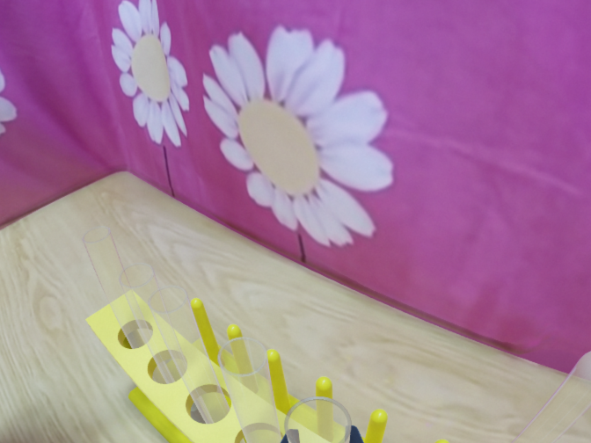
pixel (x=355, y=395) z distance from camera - 246 mm
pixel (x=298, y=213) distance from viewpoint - 311 mm
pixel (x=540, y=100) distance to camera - 156 mm
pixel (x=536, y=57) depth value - 148 mm
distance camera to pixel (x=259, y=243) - 410 mm
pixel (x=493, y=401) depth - 223 mm
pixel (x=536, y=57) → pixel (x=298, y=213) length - 218 mm
